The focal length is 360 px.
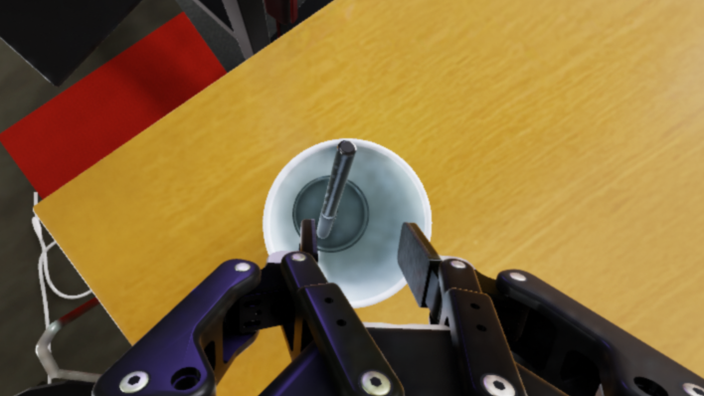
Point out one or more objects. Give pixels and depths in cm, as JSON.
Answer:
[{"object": "black pen", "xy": [343, 147], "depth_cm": 19.5}]

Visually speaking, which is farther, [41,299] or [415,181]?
[41,299]

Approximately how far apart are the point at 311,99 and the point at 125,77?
3.044 feet

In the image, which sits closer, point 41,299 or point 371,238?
point 371,238

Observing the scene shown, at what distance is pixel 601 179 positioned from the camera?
0.368m

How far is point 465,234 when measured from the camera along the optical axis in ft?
1.139

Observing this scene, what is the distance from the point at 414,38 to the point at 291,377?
12.96 inches

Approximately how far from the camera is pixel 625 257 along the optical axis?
37.3cm

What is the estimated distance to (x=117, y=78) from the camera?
0.956 meters

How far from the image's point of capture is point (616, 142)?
371mm

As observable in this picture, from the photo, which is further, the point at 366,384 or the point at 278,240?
the point at 278,240

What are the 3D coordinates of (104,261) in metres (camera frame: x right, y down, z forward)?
(-0.221, 0.056, 0.295)

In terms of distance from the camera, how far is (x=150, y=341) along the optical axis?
79 millimetres

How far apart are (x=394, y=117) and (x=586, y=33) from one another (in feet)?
0.673

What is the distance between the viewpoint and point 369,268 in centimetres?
25.1

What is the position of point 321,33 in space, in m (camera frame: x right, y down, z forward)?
(-0.030, -0.152, 0.324)

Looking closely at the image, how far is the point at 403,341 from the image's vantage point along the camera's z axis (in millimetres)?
94

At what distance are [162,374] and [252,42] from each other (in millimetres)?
861
